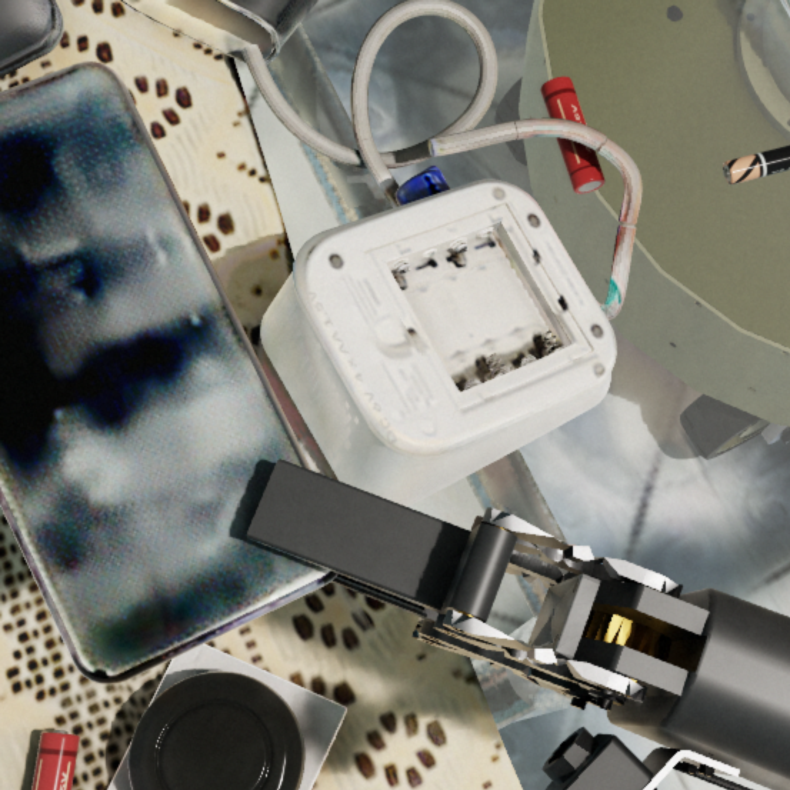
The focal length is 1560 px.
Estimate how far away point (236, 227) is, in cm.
64.4
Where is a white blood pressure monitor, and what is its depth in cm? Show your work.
Pixel: (460, 279)
Edge pixels: (297, 407), (569, 257)
Size in the image = √((569 - 297)² + (407 - 257)²) = 311 px
Real size ≈ 12.2 cm
Distance from the camera = focal length · real size / size in the image = 1560 · 12.2 / 311 = 61.2 cm
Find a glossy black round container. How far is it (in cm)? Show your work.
Pixel: (193, 749)
Edge pixels: (130, 747), (304, 747)
Size in the image = 304 - 130 = 174 px
Real size ≈ 6.2 cm
Distance from the camera = focal length · real size / size in the image = 1560 · 6.2 / 174 = 55.6 cm
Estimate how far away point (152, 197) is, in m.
0.447
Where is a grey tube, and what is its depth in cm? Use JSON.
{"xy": [420, 152], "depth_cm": 65.5}
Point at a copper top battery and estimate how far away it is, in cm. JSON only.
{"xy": [756, 162], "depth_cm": 66.5}
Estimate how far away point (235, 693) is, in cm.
57.0
